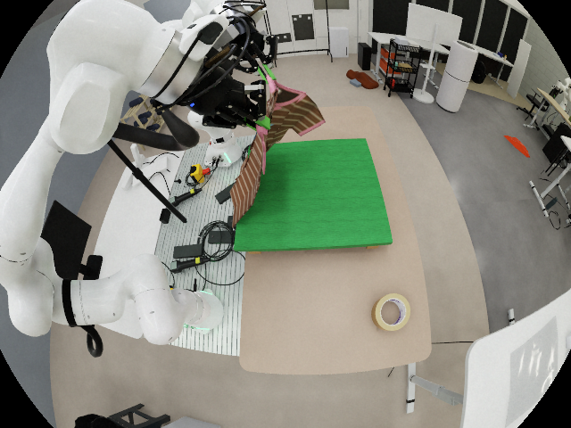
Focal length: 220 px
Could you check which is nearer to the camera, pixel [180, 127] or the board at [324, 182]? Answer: Pixel [180, 127]
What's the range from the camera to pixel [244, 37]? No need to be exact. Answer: 14in
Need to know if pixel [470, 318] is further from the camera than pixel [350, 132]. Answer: Yes
